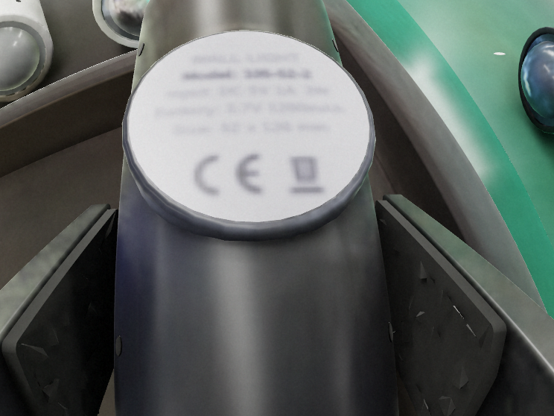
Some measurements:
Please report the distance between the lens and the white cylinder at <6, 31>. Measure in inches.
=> 5.6 inches.
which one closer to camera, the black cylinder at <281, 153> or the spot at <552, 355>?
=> The spot at <552, 355>.
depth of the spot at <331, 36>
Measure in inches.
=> 3.2 inches.
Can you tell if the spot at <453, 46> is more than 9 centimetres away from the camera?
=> Yep.
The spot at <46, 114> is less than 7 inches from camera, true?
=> Yep.
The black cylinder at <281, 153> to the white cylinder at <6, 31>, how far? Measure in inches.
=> 6.9 inches.
